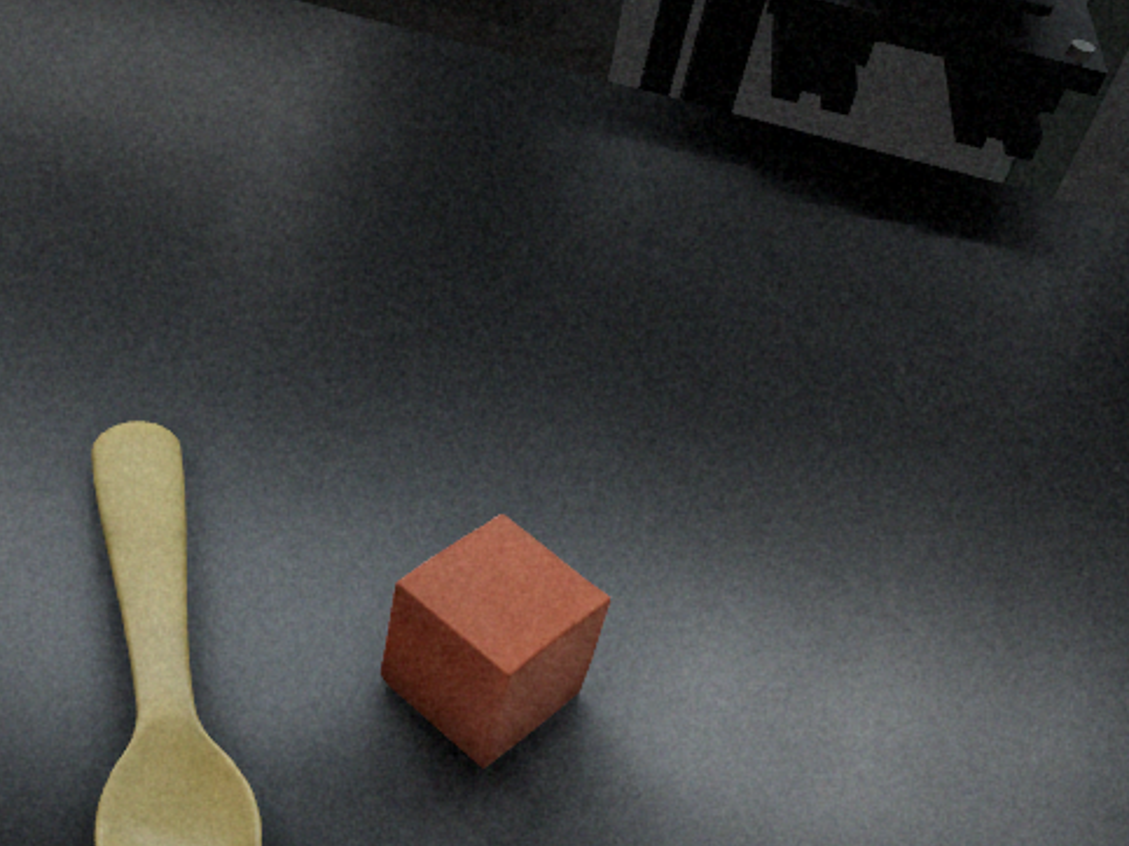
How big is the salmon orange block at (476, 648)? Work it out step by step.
True span ≈ 4.8 cm
Opposite edges: (420, 713), (558, 557)
Apparent span = √((558 − 420)² + (713 − 557)²) = 208 px
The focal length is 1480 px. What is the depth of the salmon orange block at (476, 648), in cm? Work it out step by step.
Distance = focal length × true span / apparent span = 1480 × 4.8 / 208 = 34.2 cm
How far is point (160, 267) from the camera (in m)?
0.43
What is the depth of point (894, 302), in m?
0.50
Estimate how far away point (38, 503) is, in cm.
36.3
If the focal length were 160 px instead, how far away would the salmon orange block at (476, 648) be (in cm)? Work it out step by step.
Distance = focal length × true span / apparent span = 160 × 4.8 / 208 = 3.7 cm
